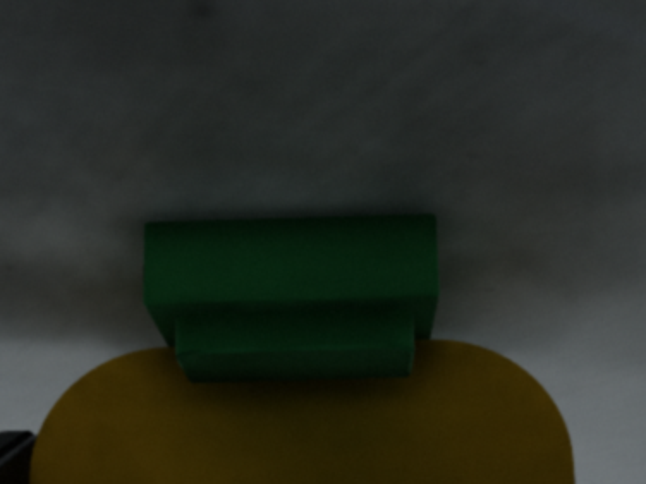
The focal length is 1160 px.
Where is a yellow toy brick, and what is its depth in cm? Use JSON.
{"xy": [512, 435], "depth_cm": 13.7}
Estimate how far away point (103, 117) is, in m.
0.103
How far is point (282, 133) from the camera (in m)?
0.107
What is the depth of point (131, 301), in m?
0.153
